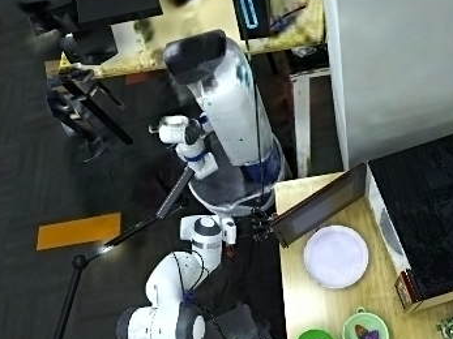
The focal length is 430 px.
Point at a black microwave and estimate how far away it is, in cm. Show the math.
Position in the image: (451, 214)
Endpoints: (356, 165), (430, 306)
Apparent span = sqrt((430 - 356)^2 + (306 - 165)^2) = 159 px
True span ≈ 50.4 cm
Depth = focal length * true span / apparent span = 430 * 50.4 / 159 = 136.3 cm
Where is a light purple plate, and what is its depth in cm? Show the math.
Position in the image: (342, 250)
Endpoints: (313, 279), (358, 233)
Apparent span = sqrt((358 - 313)^2 + (279 - 233)^2) = 64 px
True span ≈ 24.6 cm
Depth = focal length * true span / apparent span = 430 * 24.6 / 64 = 165.3 cm
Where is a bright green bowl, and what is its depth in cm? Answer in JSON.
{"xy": [308, 335], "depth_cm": 153.1}
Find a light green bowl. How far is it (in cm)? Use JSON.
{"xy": [349, 330], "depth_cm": 153.9}
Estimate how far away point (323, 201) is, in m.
1.484
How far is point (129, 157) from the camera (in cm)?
302.8
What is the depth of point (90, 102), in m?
2.606
